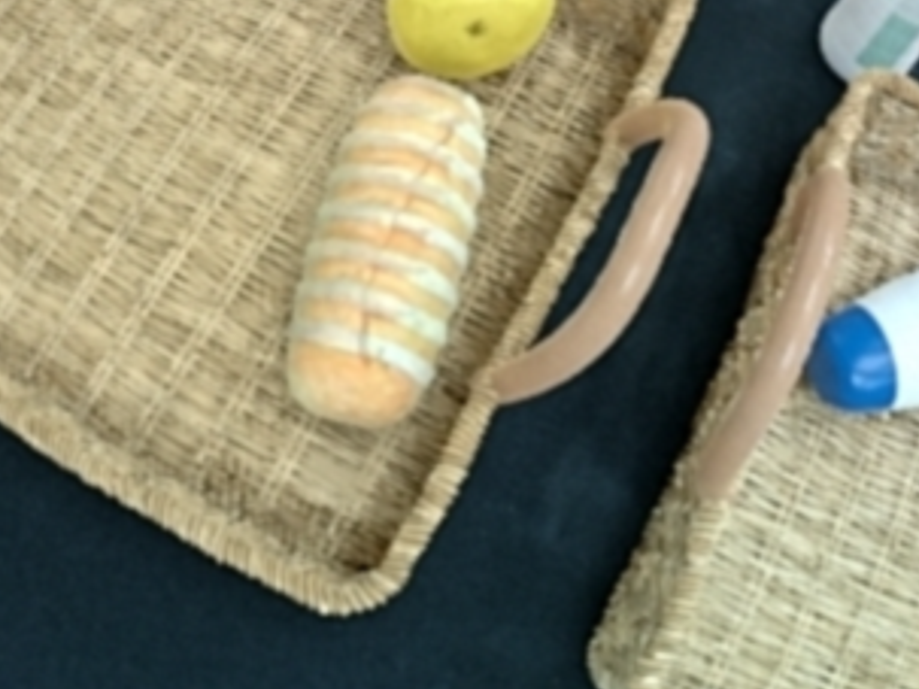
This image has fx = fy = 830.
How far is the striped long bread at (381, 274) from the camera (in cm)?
31.7
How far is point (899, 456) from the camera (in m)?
0.319
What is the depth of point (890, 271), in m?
0.342
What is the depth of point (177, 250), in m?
0.338
